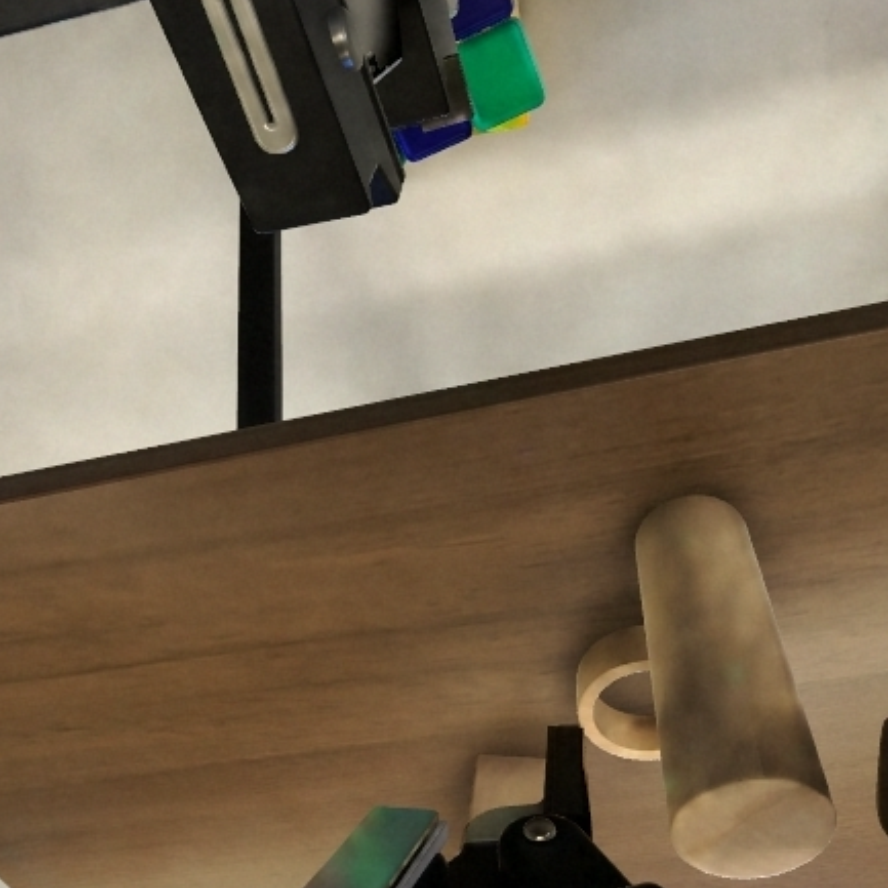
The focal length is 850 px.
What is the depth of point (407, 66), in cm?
18.1
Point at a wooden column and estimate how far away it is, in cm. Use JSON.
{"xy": [718, 763], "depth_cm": 14.7}
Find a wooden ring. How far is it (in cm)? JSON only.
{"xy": [595, 714], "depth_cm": 24.8}
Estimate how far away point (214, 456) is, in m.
0.211
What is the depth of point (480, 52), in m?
0.641
